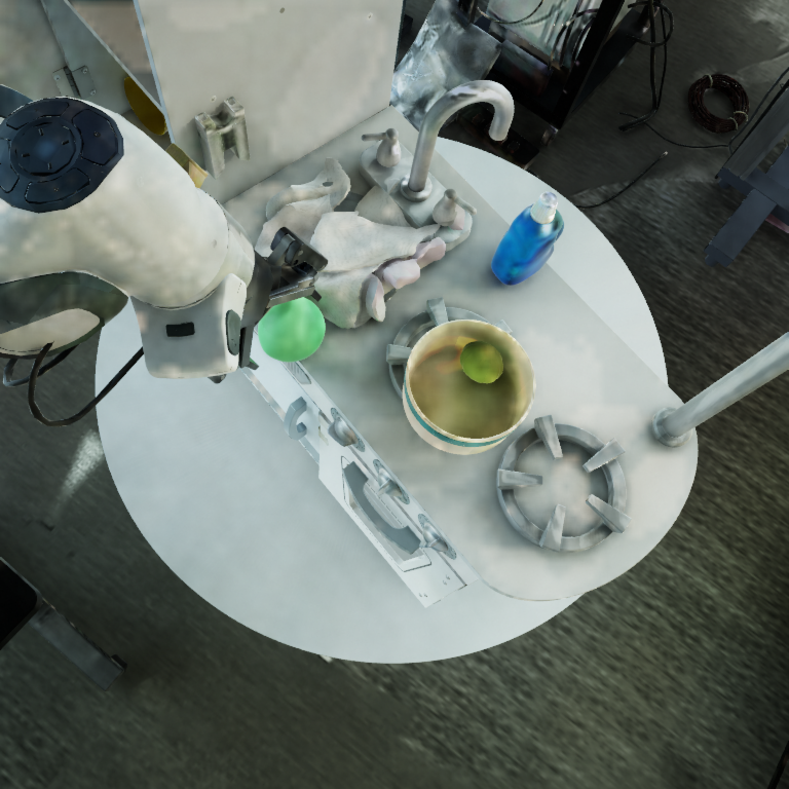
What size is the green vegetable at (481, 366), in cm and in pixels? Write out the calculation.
Actual size ≈ 4.2 cm
Edge pixels: (481, 341), (481, 383)
Apparent size = 383 - 341 = 42 px
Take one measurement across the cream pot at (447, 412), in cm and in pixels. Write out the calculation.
Actual size ≈ 13.0 cm
Edge pixels: (418, 433), (513, 338)
Apparent size = √((513 - 418)² + (433 - 338)²) = 134 px
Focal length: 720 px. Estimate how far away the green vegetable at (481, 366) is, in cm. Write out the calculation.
Distance = focal length · actual size / apparent size = 720 · 4.2 / 42 = 72.0 cm
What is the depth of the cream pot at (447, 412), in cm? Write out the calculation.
Distance = focal length · actual size / apparent size = 720 · 13.0 / 134 = 69.9 cm
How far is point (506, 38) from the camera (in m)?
2.29
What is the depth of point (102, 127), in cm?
37.9
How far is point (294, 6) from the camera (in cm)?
64.9
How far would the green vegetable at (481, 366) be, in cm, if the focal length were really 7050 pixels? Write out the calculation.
Distance = focal length · actual size / apparent size = 7050 · 4.2 / 42 = 705.0 cm
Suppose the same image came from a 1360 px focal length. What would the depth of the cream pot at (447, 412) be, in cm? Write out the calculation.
Distance = focal length · actual size / apparent size = 1360 · 13.0 / 134 = 131.9 cm
